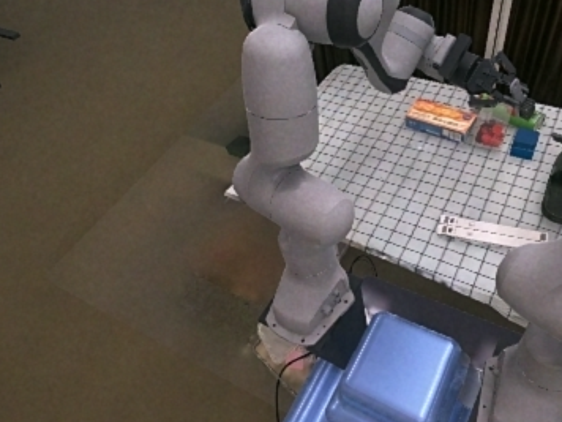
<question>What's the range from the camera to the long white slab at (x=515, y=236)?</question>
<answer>roughly 1006 mm</answer>
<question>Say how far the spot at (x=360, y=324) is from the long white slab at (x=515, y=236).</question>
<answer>roughly 480 mm</answer>
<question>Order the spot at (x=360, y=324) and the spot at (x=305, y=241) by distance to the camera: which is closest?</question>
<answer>the spot at (x=305, y=241)</answer>
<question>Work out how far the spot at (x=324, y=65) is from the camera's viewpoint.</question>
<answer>roughly 1860 mm</answer>
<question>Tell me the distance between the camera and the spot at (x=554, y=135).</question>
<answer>roughly 918 mm</answer>
